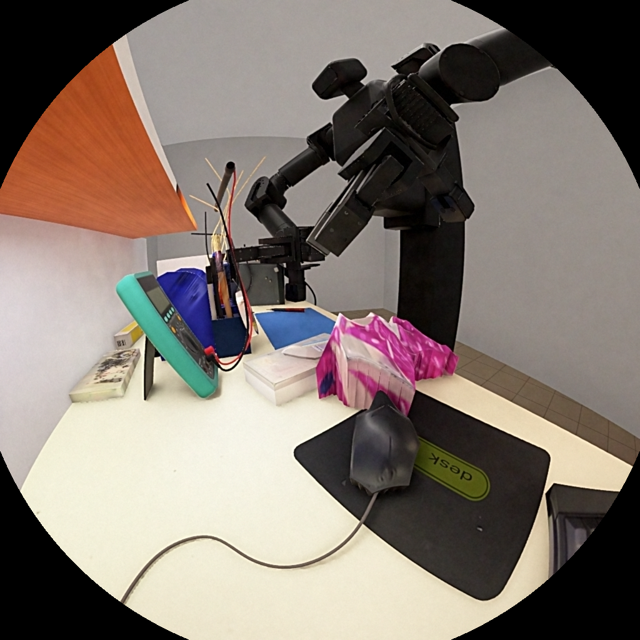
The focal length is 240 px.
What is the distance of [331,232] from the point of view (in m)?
0.193

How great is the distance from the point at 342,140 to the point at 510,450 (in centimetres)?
73.6

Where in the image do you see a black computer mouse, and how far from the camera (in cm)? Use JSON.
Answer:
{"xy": [382, 462], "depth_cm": 16.1}

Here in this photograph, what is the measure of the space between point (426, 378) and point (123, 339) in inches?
24.57

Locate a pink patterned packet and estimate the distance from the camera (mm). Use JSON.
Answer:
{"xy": [352, 358], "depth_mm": 247}

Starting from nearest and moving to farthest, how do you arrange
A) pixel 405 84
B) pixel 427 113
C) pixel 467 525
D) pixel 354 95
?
pixel 467 525
pixel 405 84
pixel 427 113
pixel 354 95

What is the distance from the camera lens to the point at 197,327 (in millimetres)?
401

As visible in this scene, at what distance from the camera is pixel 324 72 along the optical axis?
1.240 ft

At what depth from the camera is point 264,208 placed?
67.5 cm

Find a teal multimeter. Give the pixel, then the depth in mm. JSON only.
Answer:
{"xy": [146, 312], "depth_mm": 222}

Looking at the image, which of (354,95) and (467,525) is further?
(354,95)

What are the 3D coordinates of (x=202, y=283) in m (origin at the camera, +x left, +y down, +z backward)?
(0.210, -0.065, -0.387)

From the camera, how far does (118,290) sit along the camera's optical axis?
0.658ft

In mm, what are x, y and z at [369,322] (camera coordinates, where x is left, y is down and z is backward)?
(-64, 4, -305)

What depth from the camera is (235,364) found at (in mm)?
331

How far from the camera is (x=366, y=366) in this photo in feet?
0.809

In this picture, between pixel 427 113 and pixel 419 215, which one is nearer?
pixel 427 113

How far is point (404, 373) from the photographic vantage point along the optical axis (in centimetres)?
24.3

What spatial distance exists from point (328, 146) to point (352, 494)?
34.99 inches

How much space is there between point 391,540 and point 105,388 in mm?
396
